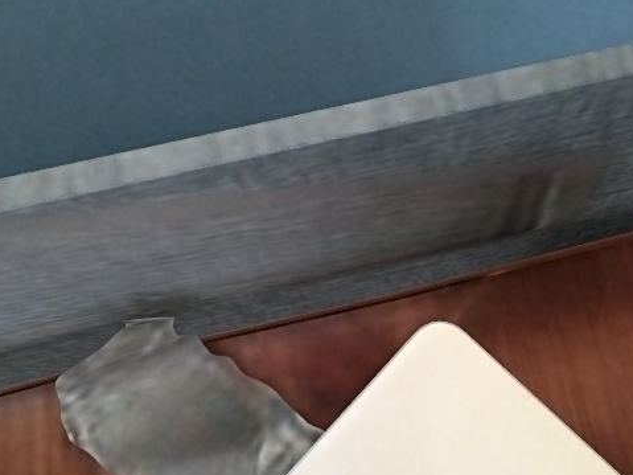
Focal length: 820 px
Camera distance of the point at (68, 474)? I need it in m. about 0.28 meters
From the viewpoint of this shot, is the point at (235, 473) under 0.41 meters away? yep
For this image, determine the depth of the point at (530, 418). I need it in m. about 0.17 meters
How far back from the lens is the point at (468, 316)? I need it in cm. about 28 centimeters
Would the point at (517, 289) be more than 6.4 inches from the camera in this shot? yep
